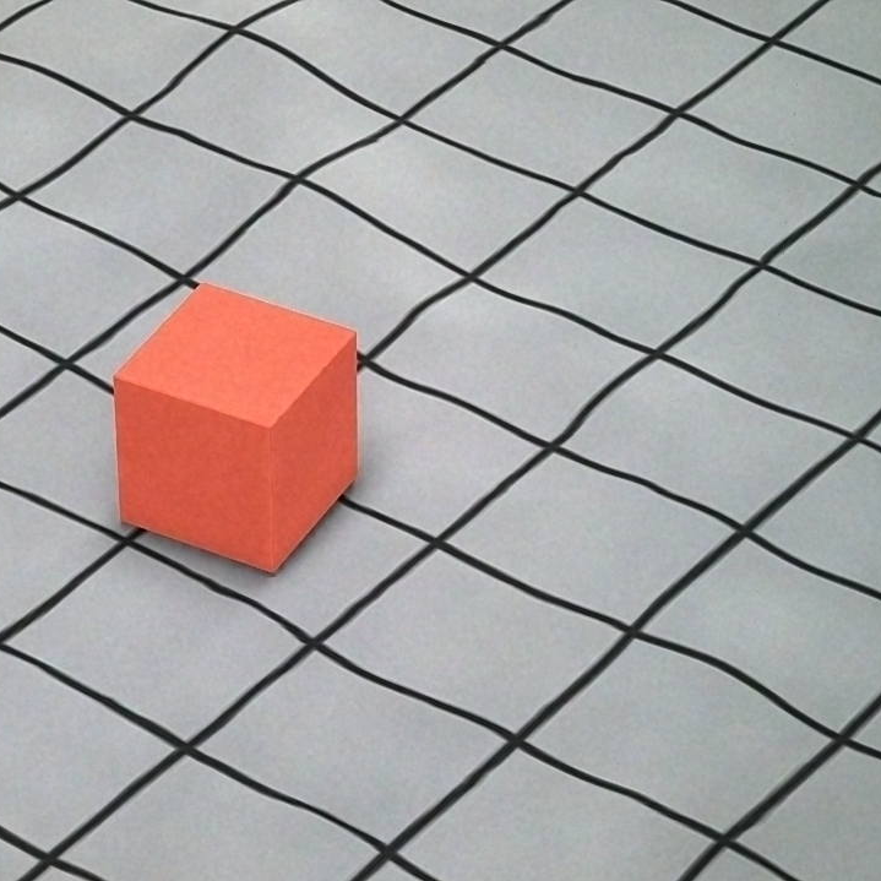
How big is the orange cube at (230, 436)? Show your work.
Real size ≈ 5.0 cm
Endpoints: (196, 546), (273, 304)
Apparent size = √((273 - 196)² + (546 - 304)²) = 254 px
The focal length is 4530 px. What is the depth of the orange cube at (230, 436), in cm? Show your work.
Depth = focal length × real size / apparent size = 4530 × 5.0 / 254 = 89.2 cm
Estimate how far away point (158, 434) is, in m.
0.887
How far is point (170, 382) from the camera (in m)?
0.882
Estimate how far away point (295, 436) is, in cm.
88.3
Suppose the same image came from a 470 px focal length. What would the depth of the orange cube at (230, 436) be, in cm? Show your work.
Depth = focal length × real size / apparent size = 470 × 5.0 / 254 = 9.3 cm
